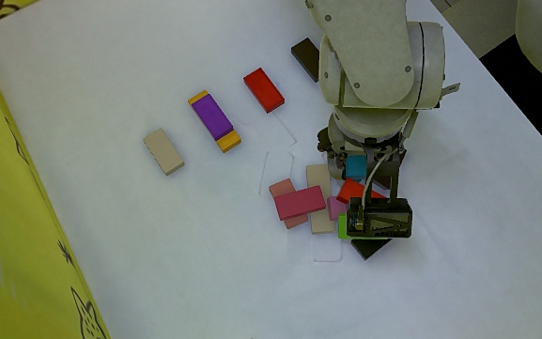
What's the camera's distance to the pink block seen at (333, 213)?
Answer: 31.1 inches
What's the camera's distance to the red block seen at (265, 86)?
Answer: 34.2 inches
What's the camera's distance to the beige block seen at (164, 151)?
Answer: 33.1 inches
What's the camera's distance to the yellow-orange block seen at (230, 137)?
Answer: 33.3 inches
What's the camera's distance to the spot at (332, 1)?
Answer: 19.5 inches
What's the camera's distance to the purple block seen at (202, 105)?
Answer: 33.4 inches
